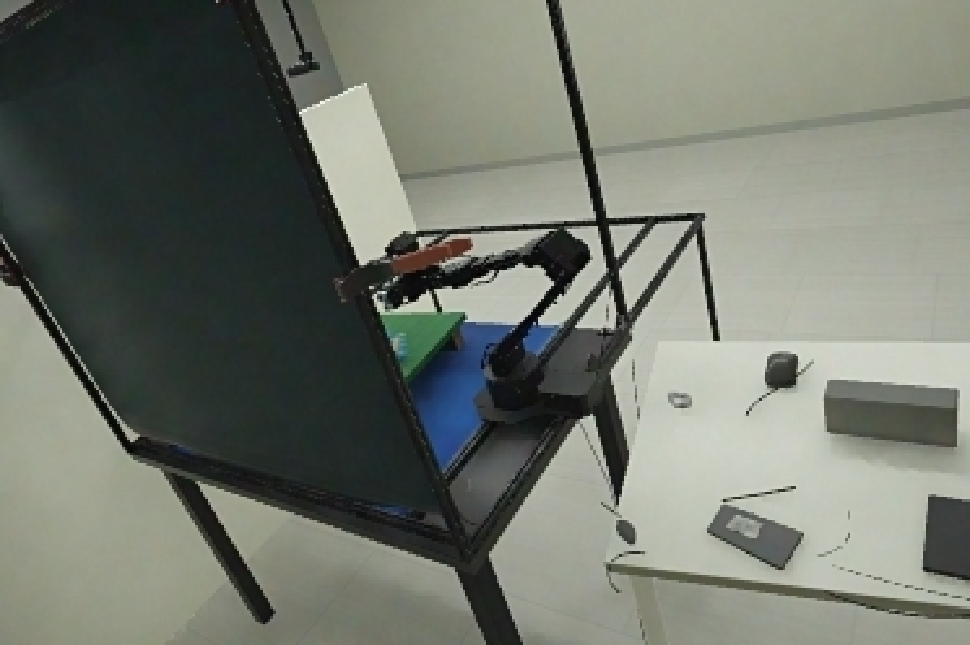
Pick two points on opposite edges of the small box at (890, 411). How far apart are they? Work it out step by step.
True size ≈ 9.5 cm
Edges: (889, 439), (893, 382)
Apparent size = √((893 − 889)² + (439 − 382)²) = 57 px
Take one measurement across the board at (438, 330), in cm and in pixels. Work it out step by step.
True size ≈ 18.5 cm
Edges: (405, 344), (467, 319)
Apparent size = √((467 − 405)² + (344 − 319)²) = 67 px
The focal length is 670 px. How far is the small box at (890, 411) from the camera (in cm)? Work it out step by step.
Distance = focal length × true size ÷ apparent size = 670 × 9.5 ÷ 57 = 111.7 cm
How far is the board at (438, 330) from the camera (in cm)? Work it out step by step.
Distance = focal length × true size ÷ apparent size = 670 × 18.5 ÷ 67 = 185.0 cm
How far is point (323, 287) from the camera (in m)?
1.00
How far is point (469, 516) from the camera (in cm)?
124.4
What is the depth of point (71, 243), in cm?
141.0
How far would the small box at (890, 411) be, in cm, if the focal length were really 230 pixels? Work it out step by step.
Distance = focal length × true size ÷ apparent size = 230 × 9.5 ÷ 57 = 38.3 cm
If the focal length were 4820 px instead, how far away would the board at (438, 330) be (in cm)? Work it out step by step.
Distance = focal length × true size ÷ apparent size = 4820 × 18.5 ÷ 67 = 1330.9 cm
